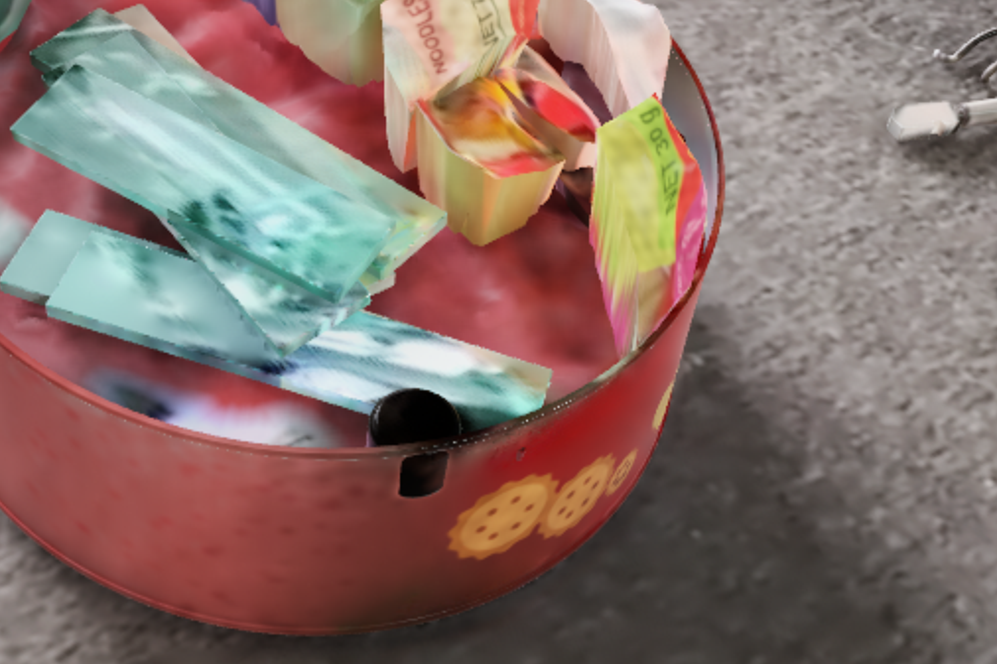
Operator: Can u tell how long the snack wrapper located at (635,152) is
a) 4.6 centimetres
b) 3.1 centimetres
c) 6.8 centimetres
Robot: c)
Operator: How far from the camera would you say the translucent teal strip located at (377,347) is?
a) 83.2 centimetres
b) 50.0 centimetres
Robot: b)
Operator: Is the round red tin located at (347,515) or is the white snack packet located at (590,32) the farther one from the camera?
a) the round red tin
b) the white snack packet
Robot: b)
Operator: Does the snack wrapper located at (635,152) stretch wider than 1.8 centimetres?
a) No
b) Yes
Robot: b)
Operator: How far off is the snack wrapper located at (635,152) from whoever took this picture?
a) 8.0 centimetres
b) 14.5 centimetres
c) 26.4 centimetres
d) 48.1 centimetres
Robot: d)
